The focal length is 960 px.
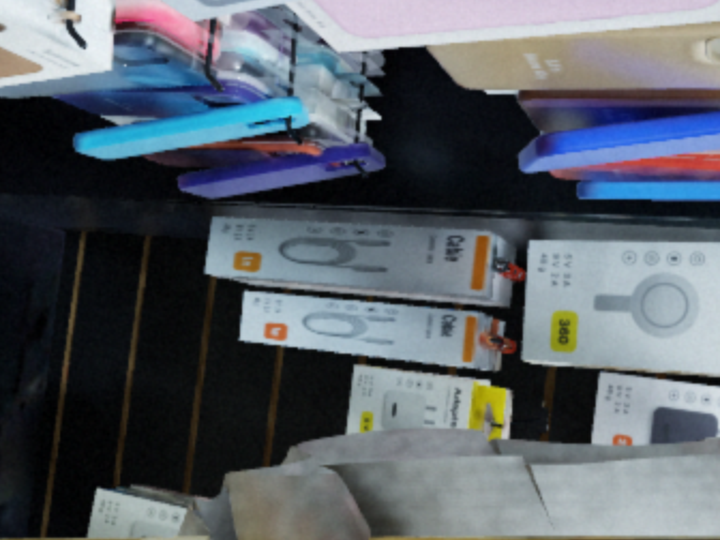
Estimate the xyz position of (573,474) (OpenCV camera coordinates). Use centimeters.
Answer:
(2.0, 2.0, 9.6)

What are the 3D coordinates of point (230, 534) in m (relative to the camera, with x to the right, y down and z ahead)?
(-0.012, 0.024, 0.086)

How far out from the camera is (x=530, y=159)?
513mm

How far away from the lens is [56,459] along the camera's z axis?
1185 mm

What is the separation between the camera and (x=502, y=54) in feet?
1.438

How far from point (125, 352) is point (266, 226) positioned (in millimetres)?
404

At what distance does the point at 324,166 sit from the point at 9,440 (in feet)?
2.142

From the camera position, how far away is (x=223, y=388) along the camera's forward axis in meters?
1.115

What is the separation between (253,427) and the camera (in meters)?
1.095

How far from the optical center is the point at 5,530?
114.7 cm

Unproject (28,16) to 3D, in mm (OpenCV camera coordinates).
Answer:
(-143, -110, 403)

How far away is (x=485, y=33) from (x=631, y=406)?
403mm

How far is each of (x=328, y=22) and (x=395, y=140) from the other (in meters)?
0.382

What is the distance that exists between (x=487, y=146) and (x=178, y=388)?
0.547m

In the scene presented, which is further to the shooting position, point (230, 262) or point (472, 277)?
point (230, 262)

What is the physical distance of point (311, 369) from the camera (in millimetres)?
1079

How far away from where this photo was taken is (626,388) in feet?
2.395

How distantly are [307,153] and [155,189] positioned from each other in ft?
0.767

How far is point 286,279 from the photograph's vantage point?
2.750 feet
